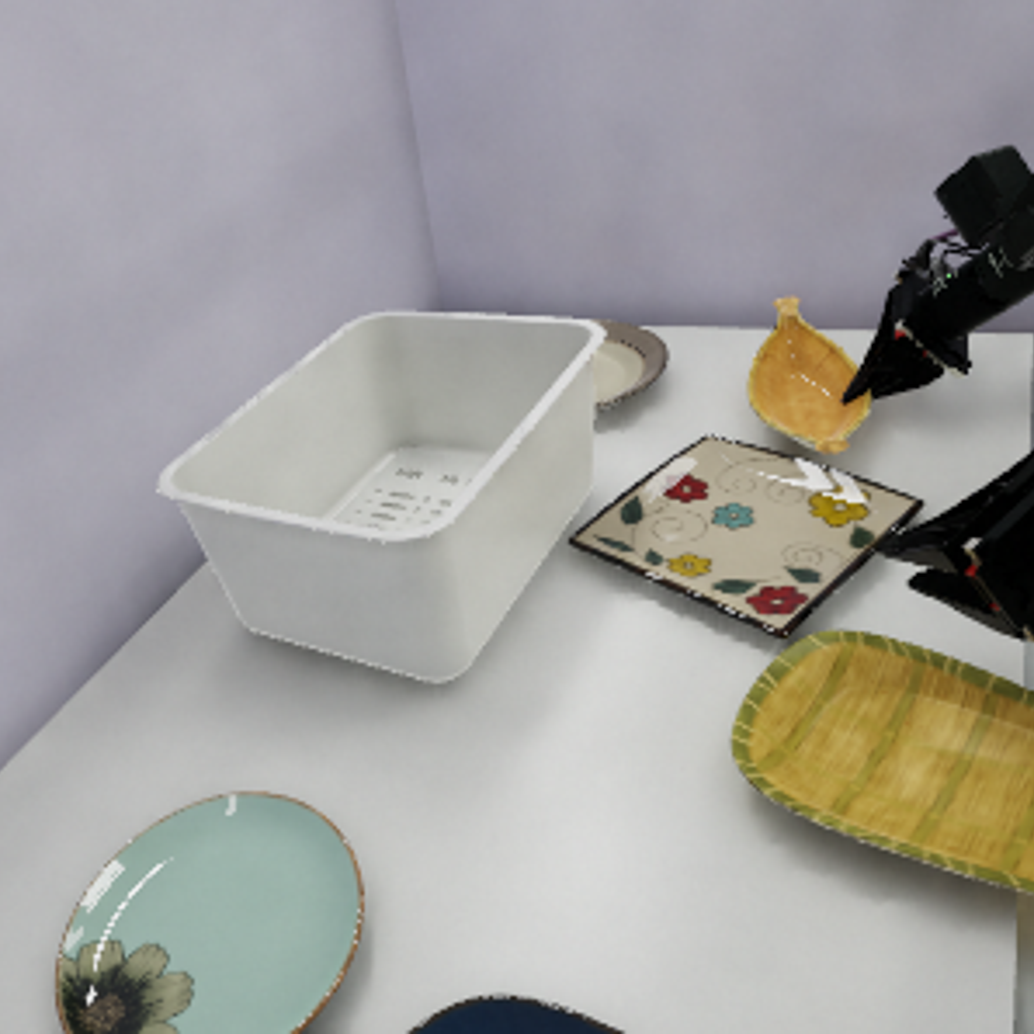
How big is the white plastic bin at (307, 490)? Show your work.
Physical span ~ 39.3 cm
Edge pixels: (246, 624), (603, 338)
Span in pixels = sqrt((603 - 246)**2 + (624 - 338)**2) = 457 px
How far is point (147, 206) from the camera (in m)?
0.88
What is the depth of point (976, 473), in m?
0.86
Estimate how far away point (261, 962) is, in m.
0.60
